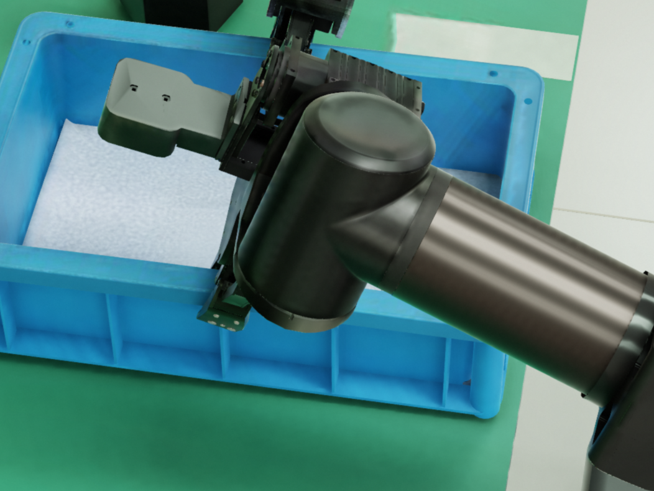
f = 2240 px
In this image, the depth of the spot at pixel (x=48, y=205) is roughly 5.4 ft.
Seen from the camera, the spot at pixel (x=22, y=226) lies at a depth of 5.3 ft.
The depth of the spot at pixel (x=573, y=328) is 4.0 ft.
